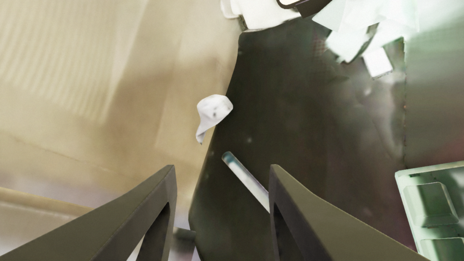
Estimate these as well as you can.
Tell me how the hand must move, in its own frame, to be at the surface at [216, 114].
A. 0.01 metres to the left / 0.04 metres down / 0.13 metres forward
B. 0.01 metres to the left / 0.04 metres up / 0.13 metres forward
A. 0.01 metres to the left / 0.04 metres down / 0.13 metres forward

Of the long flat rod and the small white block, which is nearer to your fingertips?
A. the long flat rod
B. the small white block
A. the long flat rod

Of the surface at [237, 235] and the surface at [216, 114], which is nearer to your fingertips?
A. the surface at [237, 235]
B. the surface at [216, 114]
A. the surface at [237, 235]

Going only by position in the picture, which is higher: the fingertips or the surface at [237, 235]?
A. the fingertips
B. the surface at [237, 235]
A. the fingertips

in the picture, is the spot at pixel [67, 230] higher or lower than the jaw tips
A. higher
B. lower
B. lower

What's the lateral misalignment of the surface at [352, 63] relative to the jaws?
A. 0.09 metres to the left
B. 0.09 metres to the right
B. 0.09 metres to the right

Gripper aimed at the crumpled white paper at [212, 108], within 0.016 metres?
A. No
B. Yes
A. No

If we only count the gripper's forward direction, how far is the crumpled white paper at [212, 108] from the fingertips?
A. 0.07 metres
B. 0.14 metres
B. 0.14 metres

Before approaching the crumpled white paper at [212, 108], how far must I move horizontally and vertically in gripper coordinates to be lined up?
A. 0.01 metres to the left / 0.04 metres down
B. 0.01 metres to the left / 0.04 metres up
A. 0.01 metres to the left / 0.04 metres down

